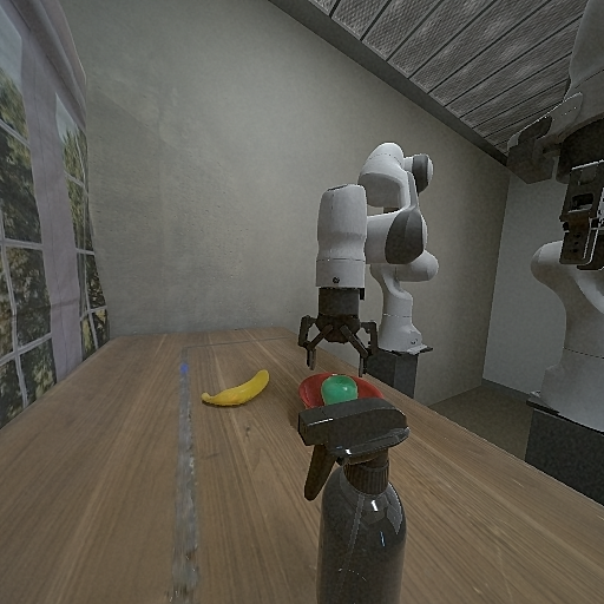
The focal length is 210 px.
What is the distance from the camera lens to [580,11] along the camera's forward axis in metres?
0.949

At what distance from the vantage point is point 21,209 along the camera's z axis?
0.403 meters

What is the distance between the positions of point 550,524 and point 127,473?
519mm

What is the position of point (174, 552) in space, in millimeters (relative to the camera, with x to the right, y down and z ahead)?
(-123, 240, 200)

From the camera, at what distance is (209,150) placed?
92.8 centimetres

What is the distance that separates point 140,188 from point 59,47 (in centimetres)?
36.6

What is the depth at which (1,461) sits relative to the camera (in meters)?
0.283

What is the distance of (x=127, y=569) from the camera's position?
187 mm

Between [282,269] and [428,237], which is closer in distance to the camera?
[282,269]

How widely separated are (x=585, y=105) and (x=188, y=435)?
0.686m

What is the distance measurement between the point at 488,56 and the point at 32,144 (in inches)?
79.91

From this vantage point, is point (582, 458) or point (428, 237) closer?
point (582, 458)

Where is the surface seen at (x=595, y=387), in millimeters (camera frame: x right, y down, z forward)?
(584, 170, 415)

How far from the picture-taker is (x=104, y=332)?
0.778 metres

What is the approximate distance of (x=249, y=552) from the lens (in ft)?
0.664

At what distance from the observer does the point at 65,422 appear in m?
0.360

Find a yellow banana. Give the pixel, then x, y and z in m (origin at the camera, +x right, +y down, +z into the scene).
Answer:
(258, 383), at (-0.097, 0.184, 0.467)

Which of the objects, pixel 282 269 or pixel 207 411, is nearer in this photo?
pixel 207 411
